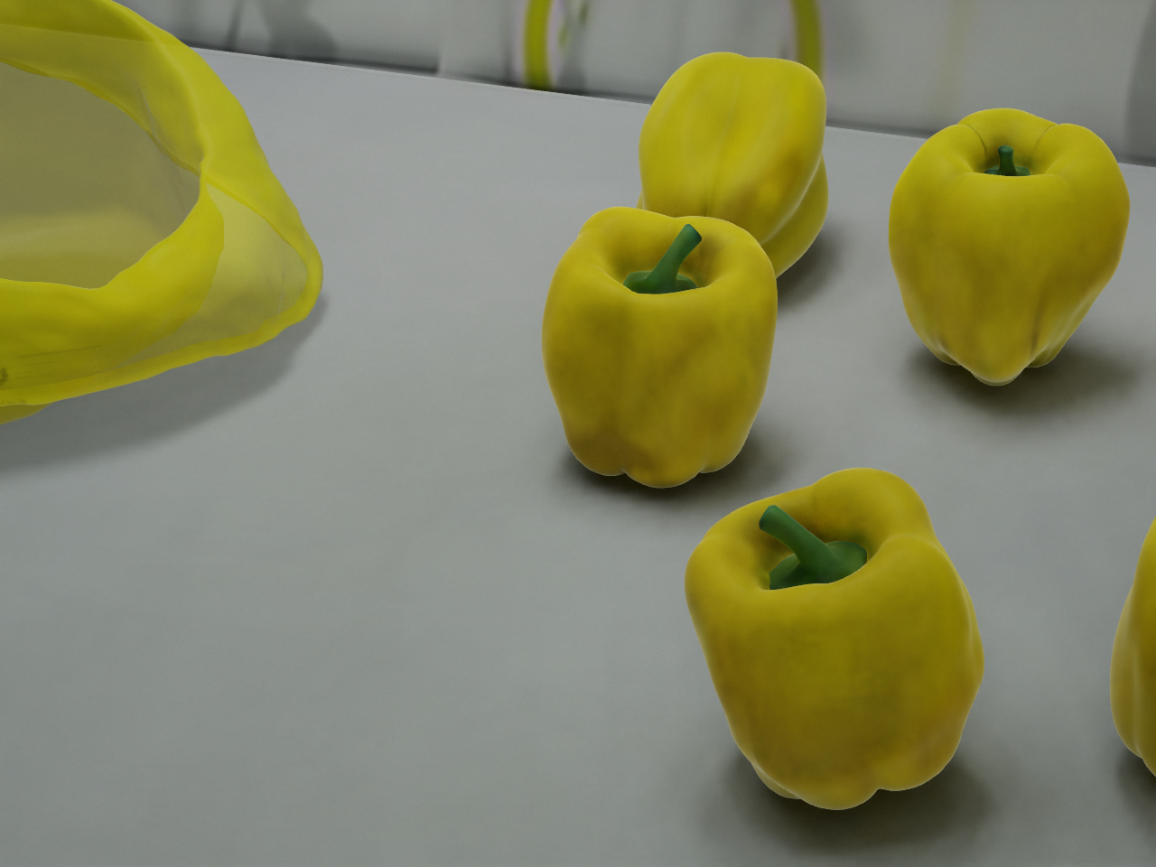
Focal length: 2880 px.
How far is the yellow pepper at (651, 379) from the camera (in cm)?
91.3
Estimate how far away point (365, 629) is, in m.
0.845
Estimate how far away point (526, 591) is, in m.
0.861
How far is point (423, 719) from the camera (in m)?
0.803
